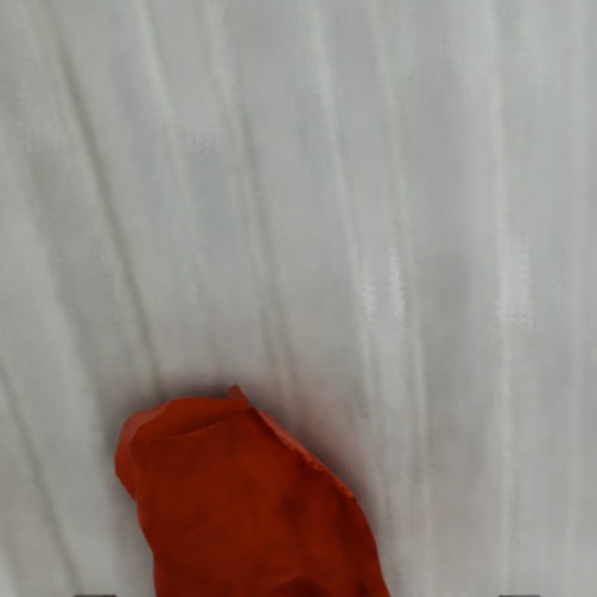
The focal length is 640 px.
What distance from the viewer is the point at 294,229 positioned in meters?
0.12

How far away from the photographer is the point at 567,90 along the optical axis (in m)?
0.11

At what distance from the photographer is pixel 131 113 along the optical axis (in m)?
0.11

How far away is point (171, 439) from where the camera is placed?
114 mm

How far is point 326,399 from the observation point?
0.13m

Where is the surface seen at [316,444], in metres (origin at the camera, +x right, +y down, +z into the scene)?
(0.004, 0.032, 0.137)

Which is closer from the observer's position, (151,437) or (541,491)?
(151,437)

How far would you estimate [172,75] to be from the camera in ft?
0.36

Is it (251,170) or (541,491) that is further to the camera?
(541,491)

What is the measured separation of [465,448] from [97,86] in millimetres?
102

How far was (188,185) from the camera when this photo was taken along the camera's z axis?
4.58 inches

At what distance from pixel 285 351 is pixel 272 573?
0.04 meters

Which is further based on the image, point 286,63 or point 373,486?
point 373,486

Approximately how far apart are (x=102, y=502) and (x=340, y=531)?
5.4cm

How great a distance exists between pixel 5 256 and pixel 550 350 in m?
0.11

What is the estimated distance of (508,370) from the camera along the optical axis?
0.13 m

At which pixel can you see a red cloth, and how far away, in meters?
(255,561), 0.117 meters

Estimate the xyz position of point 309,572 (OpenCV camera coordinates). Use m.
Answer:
(0.002, 0.052, 0.120)
